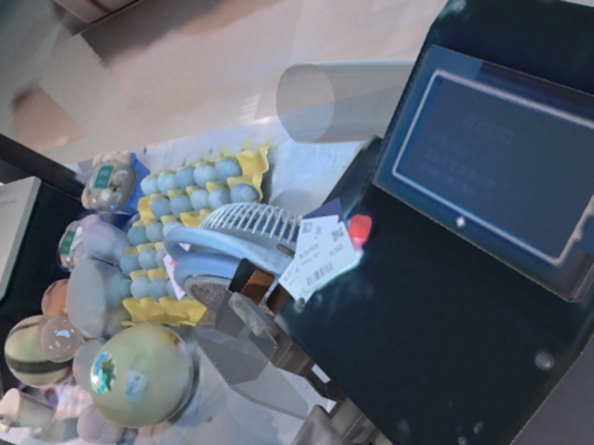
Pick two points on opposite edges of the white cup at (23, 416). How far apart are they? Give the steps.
Real size ≈ 9.2 cm
Endpoints: (0, 404), (44, 427)
Size in pixels = √((44 - 0)² + (427 - 404)²) = 50 px
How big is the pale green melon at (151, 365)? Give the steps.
Real size ≈ 15.5 cm
Endpoints: (102, 415), (180, 337)
Size in pixels = √((180 - 102)² + (415 - 337)²) = 110 px
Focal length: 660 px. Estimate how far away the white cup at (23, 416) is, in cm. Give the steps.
Depth = focal length · real size / size in pixels = 660 · 9.2 / 50 = 121.4 cm
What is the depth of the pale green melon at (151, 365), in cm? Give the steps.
Depth = focal length · real size / size in pixels = 660 · 15.5 / 110 = 93.0 cm
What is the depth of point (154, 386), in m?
0.914
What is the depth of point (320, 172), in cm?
98.9
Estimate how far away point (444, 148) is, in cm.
34.5
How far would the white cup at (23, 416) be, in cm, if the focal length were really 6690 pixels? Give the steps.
Depth = focal length · real size / size in pixels = 6690 · 9.2 / 50 = 1231.0 cm
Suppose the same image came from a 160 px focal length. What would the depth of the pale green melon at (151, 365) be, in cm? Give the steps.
Depth = focal length · real size / size in pixels = 160 · 15.5 / 110 = 22.5 cm
